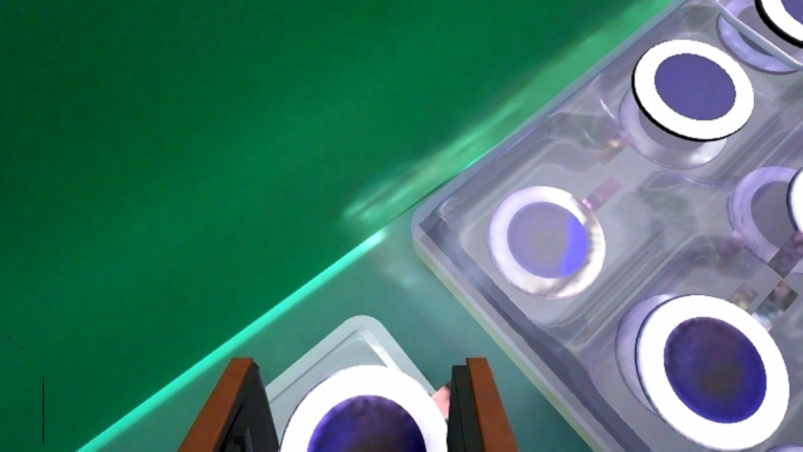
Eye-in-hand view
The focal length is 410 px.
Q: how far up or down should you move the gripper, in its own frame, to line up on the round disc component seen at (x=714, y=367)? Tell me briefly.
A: Move the gripper 1.2 cm down.
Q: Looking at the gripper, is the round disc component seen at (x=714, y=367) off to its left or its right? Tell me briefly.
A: I'm going with right.
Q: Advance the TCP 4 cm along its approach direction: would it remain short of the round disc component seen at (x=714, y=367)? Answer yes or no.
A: no
